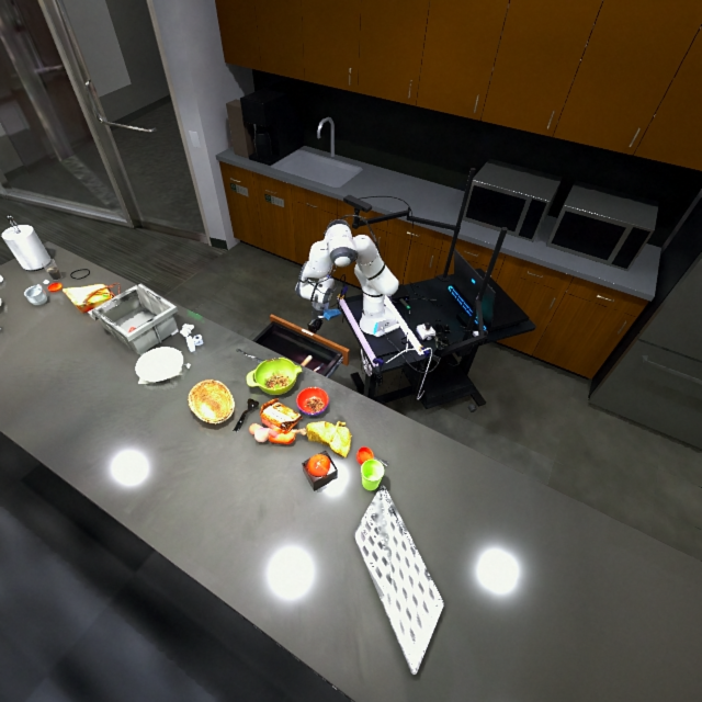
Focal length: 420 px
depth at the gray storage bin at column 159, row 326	2.05 m.
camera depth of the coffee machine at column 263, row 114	3.19 m.
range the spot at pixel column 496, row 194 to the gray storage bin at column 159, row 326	2.22 m.
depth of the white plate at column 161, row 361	2.03 m.
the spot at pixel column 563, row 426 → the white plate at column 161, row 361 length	2.62 m.
